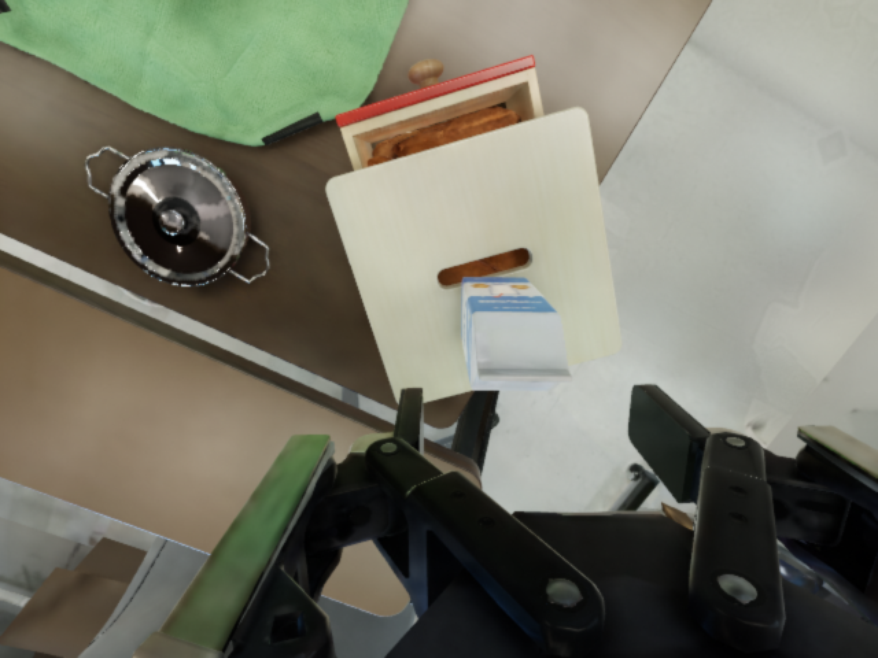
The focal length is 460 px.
Say whether the silver pot lid located at (177, 243) is less than 45 centimeters from the pincer tips.
Options: Yes | No
Answer: Yes
Along the approach axis only, how far from the fingertips to the wooden box located at (538, 178)?
Options: 11.8 centimeters | 7.9 centimeters | 26.0 centimeters | 17.5 centimeters
Answer: 11.8 centimeters
Find the left/right offset of the blue white milk carton located at (500, 321) relative to the tips of the gripper. Use centimeters.
Answer: Left by 0.3 centimeters
In the wrist camera's image, what's the vertical gap between pixel (26, 224) and the gripper's pointing direction?
Options: up by 4.8 centimeters | down by 4.8 centimeters
Answer: up by 4.8 centimeters
Give me the fingertip distance to the metal pot located at (266, 258).
Options: 39.9 centimeters | 26.3 centimeters
Answer: 26.3 centimeters
Is pixel (548, 183) at a distance of less than 6 centimeters from the tips of the gripper fingers?
Options: Yes | No
Answer: No
I need to know whether pixel (318, 343) is less than 60 centimeters from the hand's fingertips.
Options: Yes | No
Answer: Yes
Left or right: where is the wooden box located at (538, 178) relative to the jaws?
Options: right | left
Answer: right
